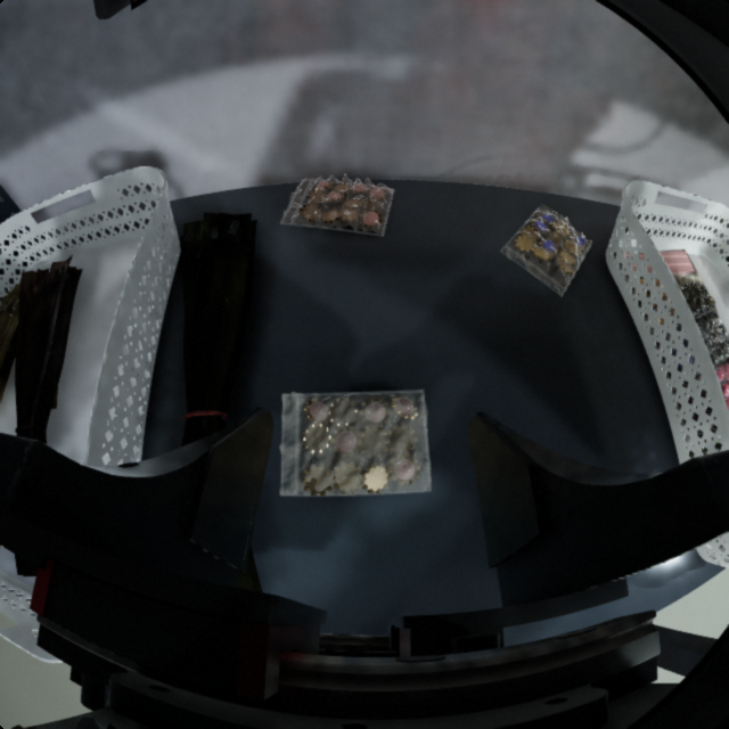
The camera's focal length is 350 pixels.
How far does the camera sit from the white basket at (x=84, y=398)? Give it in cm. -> Around 19.8 centimeters.
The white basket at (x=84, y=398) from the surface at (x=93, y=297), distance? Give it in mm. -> 90 millimeters or so.
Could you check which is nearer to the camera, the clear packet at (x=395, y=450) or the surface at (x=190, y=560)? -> That's the surface at (x=190, y=560).
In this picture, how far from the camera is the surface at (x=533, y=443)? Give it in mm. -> Its depth is about 100 millimeters.
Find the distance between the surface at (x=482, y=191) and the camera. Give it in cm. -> Its depth is about 28.0 centimeters.
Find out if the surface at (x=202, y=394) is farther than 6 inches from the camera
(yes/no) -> yes
